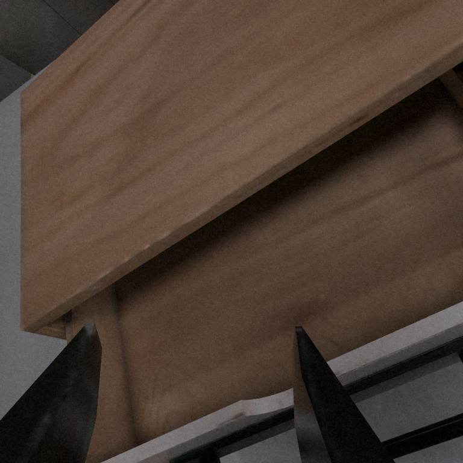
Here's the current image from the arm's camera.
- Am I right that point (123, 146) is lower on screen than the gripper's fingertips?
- no
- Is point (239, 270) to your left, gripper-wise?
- no
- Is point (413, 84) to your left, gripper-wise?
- no
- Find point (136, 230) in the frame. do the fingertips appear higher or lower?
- lower
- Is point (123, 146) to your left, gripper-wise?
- yes
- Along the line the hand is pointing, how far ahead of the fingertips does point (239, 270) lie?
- 18 centimeters
